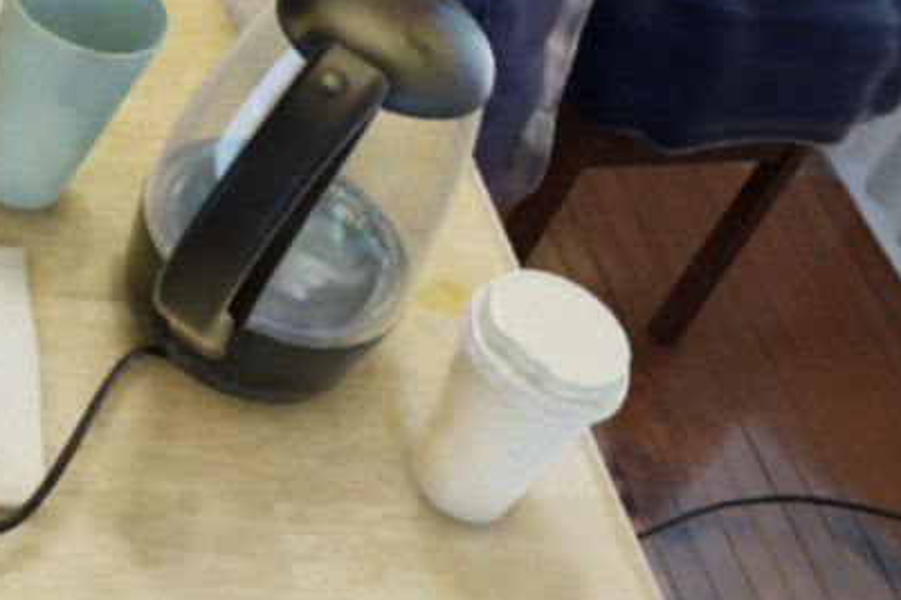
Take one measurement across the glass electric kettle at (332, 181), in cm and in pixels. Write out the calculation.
Physical span ~ 14.7 cm
Edges: (184, 107), (442, 236)
Span in pixels = sqrt((442 - 184)**2 + (236 - 107)**2) = 288 px
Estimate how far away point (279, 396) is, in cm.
103.9
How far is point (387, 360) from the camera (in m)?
1.112
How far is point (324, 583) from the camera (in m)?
0.968
